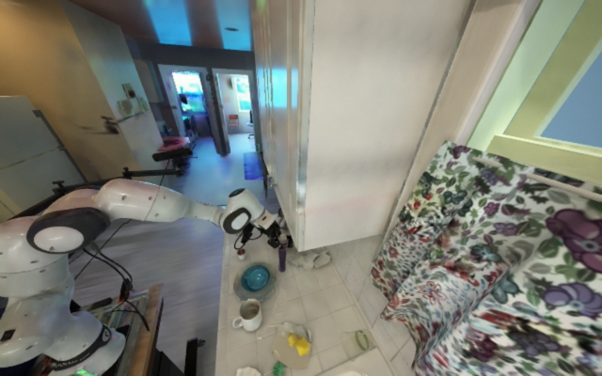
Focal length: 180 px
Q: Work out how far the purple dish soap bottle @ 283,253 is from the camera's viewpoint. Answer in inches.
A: 34.2
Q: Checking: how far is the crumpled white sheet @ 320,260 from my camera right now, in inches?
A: 40.8
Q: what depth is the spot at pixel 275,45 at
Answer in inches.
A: 17.4
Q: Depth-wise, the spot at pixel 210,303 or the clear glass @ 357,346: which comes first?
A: clear glass @ 357,346
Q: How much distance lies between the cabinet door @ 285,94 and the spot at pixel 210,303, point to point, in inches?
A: 78.8
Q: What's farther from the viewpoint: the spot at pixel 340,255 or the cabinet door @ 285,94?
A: spot at pixel 340,255
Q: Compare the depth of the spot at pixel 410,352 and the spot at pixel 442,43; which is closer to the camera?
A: spot at pixel 442,43
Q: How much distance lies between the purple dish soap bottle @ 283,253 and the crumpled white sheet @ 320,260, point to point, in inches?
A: 11.1
